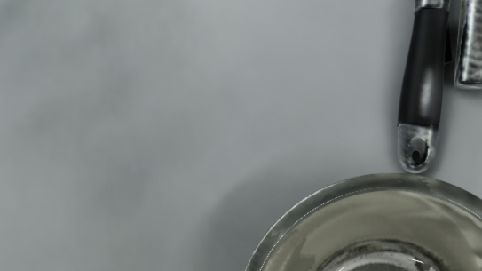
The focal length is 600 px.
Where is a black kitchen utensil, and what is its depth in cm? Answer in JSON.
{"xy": [427, 88], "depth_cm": 43.2}
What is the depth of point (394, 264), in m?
0.45
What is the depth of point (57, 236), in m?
0.48
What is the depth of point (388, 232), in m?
0.44
